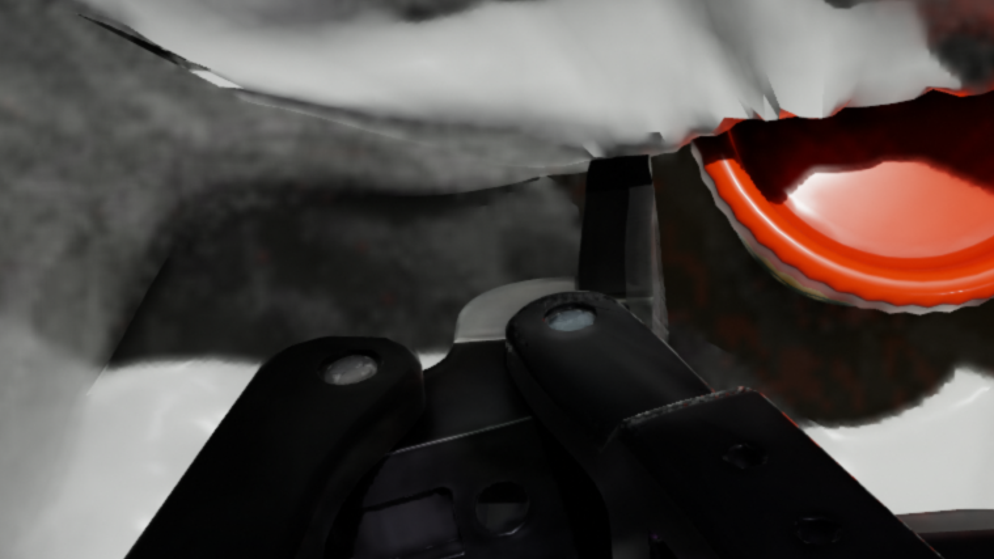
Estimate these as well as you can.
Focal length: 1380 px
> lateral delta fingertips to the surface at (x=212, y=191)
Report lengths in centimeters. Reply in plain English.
The lateral shift required before the jaws line up with the surface at (x=212, y=191) is 9.3 cm left.
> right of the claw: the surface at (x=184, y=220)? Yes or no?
No
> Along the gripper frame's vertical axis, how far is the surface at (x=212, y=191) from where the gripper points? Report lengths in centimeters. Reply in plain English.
The up/down offset of the surface at (x=212, y=191) from the tool axis, in the end effector's frame, is 1.2 cm down.
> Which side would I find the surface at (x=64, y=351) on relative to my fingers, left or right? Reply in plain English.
To grasp the surface at (x=64, y=351), the jaws have to slide left.
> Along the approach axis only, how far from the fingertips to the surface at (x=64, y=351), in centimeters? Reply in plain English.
In the pointing direction, the distance still to close between the jaws and the surface at (x=64, y=351) is 0.9 cm.
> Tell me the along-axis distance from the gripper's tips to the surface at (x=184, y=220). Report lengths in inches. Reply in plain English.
Moving straight along its axis, the tool tip reaches the level of the surface at (x=184, y=220) after 1.2 in.
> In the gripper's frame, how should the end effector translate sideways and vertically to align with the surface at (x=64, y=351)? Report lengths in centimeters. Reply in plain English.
The alignment correction needed for the surface at (x=64, y=351) in the end effector's frame is 10.9 cm left and 2.6 cm down.
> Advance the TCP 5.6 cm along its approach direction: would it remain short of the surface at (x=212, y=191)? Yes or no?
No
